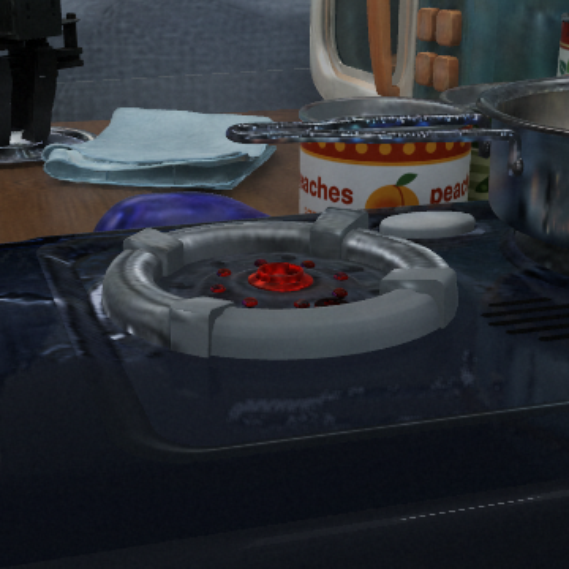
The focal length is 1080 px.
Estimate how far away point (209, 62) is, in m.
0.812
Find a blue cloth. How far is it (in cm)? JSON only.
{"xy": [187, 160], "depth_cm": 52.9}
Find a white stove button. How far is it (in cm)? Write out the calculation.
Pixel: (419, 226)
Edge pixels: (379, 225), (474, 225)
Apparent size = 474 - 379 = 95 px
True size ~ 2.8 cm
Depth = focal length * true size / apparent size = 1080 * 2.8 / 95 = 31.8 cm
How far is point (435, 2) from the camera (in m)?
0.546
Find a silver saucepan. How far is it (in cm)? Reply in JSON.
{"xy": [557, 182], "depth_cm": 25.7}
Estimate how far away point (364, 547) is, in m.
0.164
